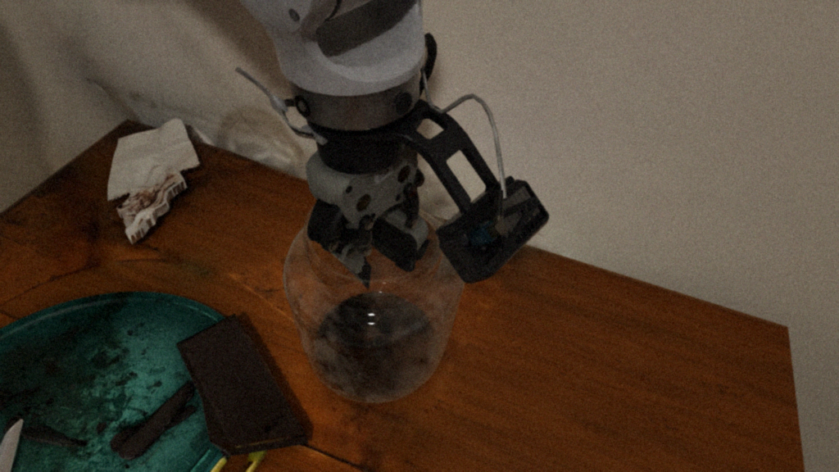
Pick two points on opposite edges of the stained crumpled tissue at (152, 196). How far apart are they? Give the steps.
Actual size ≈ 9.1 cm
Opposite edges: (125, 224), (178, 171)
Size in pixels = √((178 − 125)² + (224 − 171)²) = 75 px
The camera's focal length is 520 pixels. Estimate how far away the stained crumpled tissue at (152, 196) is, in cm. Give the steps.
Depth = focal length × actual size ÷ size in pixels = 520 × 9.1 ÷ 75 = 63.1 cm
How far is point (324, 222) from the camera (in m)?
0.344
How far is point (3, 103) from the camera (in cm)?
91.0
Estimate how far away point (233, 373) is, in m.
0.453
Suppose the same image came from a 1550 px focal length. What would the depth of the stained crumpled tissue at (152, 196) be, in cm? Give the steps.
Depth = focal length × actual size ÷ size in pixels = 1550 × 9.1 ÷ 75 = 188.1 cm
